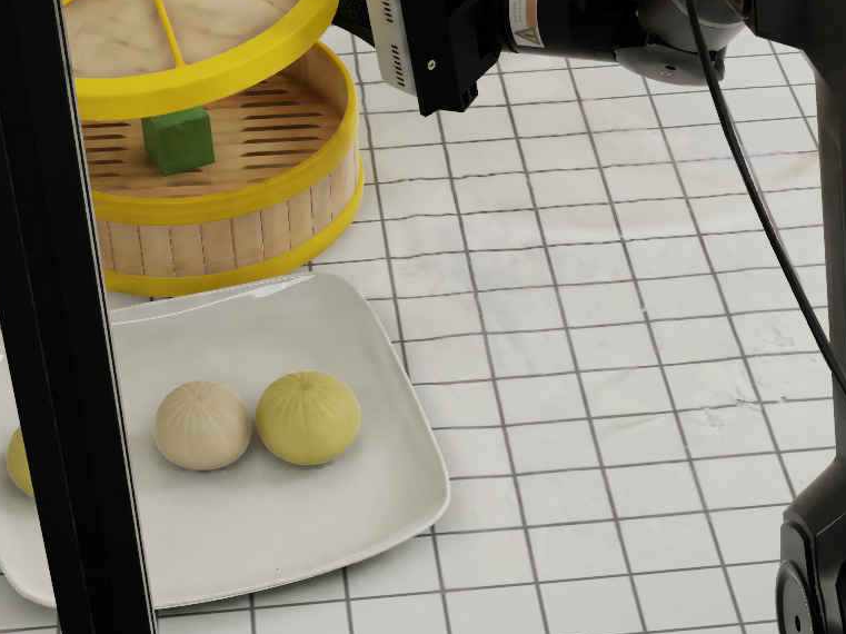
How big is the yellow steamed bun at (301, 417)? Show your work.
Actual size ≈ 5.6 cm
Edge pixels: (255, 417), (361, 417)
Apparent size = 361 - 255 = 106 px
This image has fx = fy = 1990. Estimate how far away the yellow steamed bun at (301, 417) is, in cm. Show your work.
Depth = focal length · actual size / apparent size = 1990 · 5.6 / 106 = 105.1 cm
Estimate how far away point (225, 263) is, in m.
1.16
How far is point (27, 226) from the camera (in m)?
0.57
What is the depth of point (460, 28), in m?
1.06
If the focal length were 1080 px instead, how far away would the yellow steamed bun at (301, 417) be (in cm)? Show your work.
Depth = focal length · actual size / apparent size = 1080 · 5.6 / 106 = 57.1 cm
